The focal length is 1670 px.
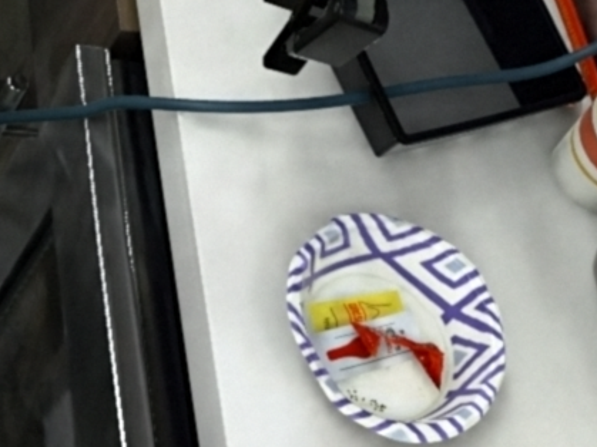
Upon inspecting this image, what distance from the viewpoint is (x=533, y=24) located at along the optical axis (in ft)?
3.90

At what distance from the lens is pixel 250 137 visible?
1.09m

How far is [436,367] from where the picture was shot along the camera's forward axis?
1056 mm

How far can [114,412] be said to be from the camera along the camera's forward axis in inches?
40.45

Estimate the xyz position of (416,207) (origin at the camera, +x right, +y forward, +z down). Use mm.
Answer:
(79, 1125, -11)

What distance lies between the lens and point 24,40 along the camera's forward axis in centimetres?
142.9

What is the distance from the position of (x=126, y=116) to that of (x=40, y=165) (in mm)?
95

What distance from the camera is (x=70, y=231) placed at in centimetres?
112.1

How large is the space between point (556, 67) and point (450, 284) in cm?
18.4

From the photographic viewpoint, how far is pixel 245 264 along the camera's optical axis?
1046 millimetres

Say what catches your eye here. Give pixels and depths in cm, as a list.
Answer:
- patterned bowl (406, 387): 105.3 cm
- thin orange stick (562, 2): 126.5 cm
- appliance door (7, 430): 125.8 cm

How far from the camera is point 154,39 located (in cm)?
112.2

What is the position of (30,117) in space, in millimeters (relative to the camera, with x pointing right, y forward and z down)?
(-182, 1131, -72)
